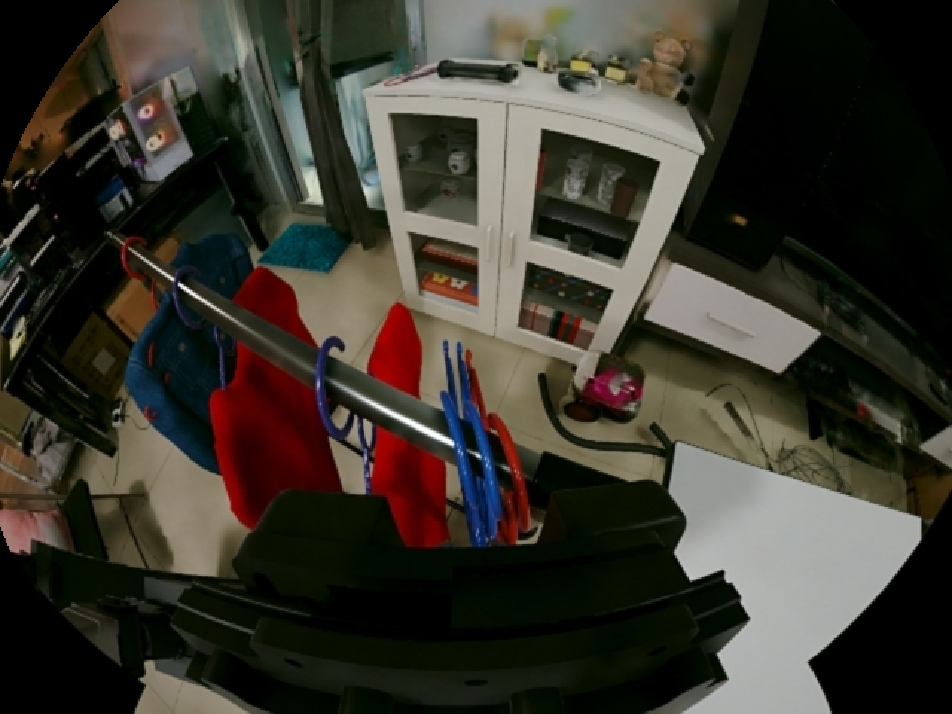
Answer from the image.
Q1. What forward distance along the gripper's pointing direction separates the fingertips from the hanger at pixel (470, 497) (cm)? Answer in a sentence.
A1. In the pointing direction, the distance still to close between the jaws and the hanger at pixel (470, 497) is 1.6 centimeters.

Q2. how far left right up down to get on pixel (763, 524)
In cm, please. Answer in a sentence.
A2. Getting the TCP in line with pixel (763, 524) takes 36.9 centimeters right and 16.6 centimeters down.

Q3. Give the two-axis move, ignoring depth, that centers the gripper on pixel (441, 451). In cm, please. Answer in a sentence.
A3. The end effector points straight at pixel (441, 451) after shifting 1.4 centimeters left and 3.3 centimeters up.

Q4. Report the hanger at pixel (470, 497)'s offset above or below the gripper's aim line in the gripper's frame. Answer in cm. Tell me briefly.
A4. Move the gripper 1.8 centimeters up.

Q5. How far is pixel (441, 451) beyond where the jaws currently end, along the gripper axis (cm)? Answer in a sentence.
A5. The forward offset of pixel (441, 451) from the gripper's fingertips along the approach axis is 3.3 centimeters.

